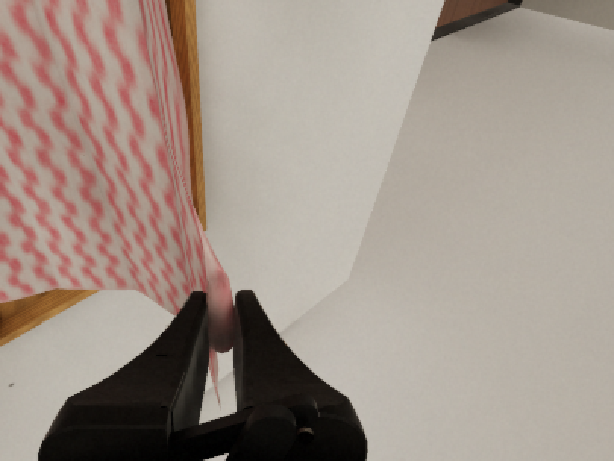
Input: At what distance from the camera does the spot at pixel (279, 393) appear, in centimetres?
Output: ~8.7 centimeters
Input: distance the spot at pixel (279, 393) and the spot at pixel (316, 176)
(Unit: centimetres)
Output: ~46.7 centimeters
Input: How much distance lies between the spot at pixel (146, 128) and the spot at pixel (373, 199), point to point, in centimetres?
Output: ~62.5 centimeters
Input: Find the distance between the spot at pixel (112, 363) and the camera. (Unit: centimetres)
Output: ~43.7 centimeters
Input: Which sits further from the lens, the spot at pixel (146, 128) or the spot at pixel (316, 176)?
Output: the spot at pixel (316, 176)
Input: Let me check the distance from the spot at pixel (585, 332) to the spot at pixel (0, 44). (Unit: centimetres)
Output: ~105.7 centimeters
